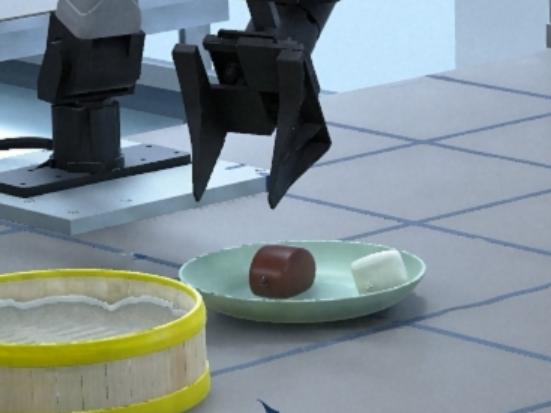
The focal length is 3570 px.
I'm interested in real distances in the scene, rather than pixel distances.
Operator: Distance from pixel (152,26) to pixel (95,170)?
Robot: Approximately 1.09 meters.
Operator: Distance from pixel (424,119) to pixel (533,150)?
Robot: Approximately 0.19 meters.
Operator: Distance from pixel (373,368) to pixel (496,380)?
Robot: Approximately 0.10 meters.
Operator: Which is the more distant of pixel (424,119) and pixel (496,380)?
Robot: Pixel (424,119).
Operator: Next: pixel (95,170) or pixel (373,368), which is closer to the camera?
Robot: Pixel (373,368).
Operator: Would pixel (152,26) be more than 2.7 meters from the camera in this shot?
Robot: Yes.
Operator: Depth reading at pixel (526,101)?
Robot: Approximately 3.64 meters.
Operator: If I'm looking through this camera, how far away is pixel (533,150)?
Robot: Approximately 3.41 meters.
